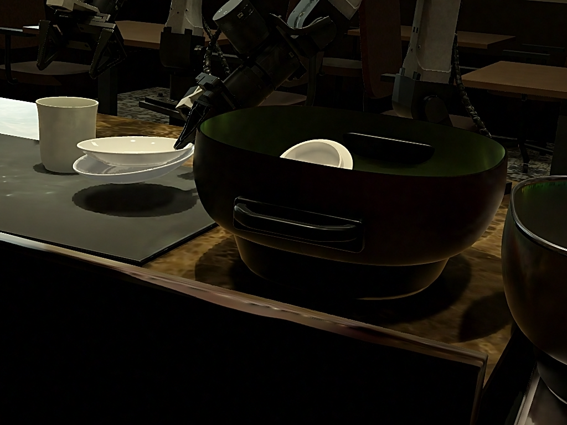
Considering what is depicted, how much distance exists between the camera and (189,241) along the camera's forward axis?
98.7cm

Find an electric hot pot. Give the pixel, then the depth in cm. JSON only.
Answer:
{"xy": [268, 207], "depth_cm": 78.4}

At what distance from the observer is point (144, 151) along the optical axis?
45.38 inches

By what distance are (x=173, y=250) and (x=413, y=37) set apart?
50.5cm

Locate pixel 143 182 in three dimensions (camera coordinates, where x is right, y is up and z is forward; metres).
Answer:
(-0.198, 0.043, 1.200)

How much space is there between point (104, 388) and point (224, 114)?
344 mm

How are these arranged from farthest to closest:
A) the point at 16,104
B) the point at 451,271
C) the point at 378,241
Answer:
the point at 16,104
the point at 451,271
the point at 378,241

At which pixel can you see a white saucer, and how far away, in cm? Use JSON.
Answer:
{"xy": [154, 145], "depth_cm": 116.4}

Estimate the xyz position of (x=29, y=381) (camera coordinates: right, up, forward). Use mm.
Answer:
(-246, -163, 820)

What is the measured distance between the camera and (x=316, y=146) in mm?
1007

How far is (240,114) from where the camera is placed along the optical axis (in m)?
1.00

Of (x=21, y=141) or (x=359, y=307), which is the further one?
(x=21, y=141)

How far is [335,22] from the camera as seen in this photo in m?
1.14

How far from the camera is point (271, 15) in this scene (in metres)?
1.12

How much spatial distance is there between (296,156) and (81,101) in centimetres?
41.5

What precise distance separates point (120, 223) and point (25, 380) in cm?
24.9

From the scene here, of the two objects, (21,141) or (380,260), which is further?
(21,141)

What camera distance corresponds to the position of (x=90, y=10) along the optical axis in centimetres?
132.6

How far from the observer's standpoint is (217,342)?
26.84 inches
